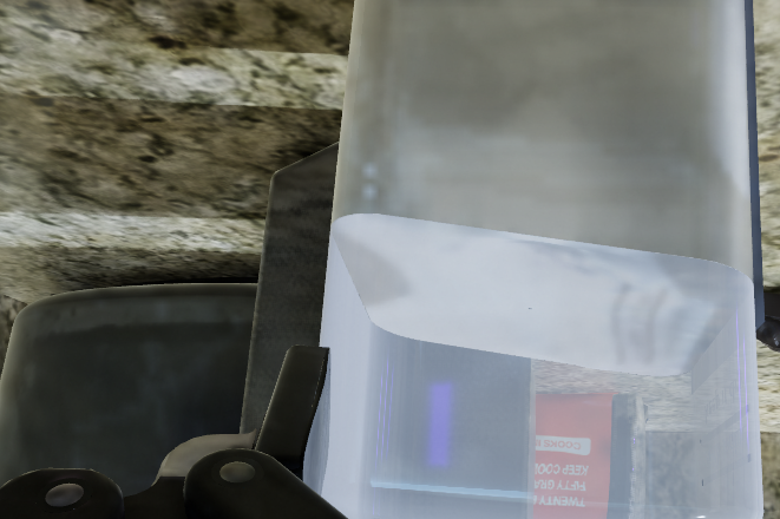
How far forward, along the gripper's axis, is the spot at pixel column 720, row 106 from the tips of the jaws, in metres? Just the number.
0.011

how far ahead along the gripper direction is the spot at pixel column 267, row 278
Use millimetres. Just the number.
137

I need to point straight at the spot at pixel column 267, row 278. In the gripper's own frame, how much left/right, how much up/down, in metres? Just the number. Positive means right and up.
-0.082, -0.034

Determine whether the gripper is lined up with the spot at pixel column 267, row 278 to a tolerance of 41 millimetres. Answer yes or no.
No.

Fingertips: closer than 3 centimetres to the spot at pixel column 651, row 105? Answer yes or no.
No.

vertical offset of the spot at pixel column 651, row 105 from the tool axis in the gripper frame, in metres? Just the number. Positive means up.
0.048

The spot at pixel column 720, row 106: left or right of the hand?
right

